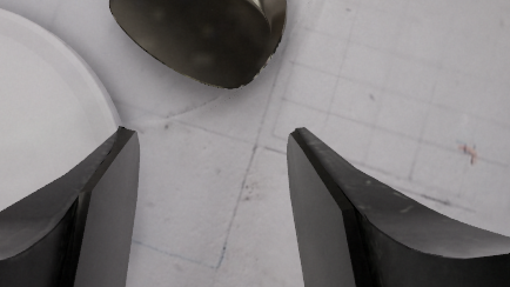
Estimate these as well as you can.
**Question:** Which way to the silver spatula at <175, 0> from the tool tip, left or right?
**Answer:** Left

**Question:** How far off is the spot at <159, 101> from the hand's fingertips (inches)?
**Answer:** 5.1 inches

**Question:** How far is it, along the gripper's heading, from the fingertips to the spot at <355, 160> (inches)?
**Answer:** 1.9 inches

**Question:** Is the tool tip left of the spot at <355, 160>? Yes or no?
**Answer:** Yes

**Question:** How far forward along the gripper's pointing direction does the silver spatula sit relative to the gripper's fingertips (inches)?
**Answer:** 4.6 inches

